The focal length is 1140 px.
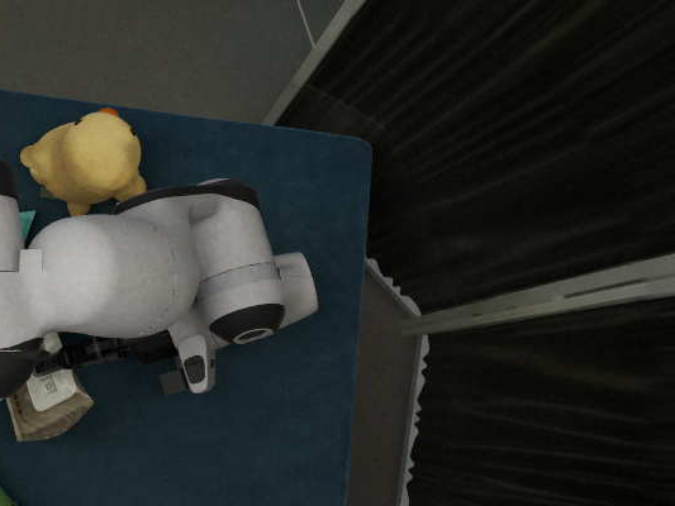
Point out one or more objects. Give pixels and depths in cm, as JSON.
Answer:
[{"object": "yellow plush toy", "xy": [104, 170], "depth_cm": 136.5}]

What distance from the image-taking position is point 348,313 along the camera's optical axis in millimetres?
1565

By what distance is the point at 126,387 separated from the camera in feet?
4.87

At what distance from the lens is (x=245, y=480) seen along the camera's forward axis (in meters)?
1.50

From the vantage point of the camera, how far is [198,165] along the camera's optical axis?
154.7cm

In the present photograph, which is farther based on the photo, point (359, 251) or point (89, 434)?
point (359, 251)

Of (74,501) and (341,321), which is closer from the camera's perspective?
(74,501)

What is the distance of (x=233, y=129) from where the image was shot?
5.132 ft

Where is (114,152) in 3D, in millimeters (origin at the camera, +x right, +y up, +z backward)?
(-267, 121, -1362)

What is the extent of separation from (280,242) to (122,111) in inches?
10.91

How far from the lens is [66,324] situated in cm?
94.1

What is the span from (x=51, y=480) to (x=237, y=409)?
0.837 ft

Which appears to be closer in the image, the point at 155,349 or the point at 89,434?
the point at 155,349

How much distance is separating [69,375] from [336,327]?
1.247ft

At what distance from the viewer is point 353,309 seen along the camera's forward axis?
156.7cm

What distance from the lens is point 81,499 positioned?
145.4 centimetres

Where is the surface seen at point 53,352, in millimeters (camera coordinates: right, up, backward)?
(-339, -119, -1355)

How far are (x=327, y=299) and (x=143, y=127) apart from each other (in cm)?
34.2
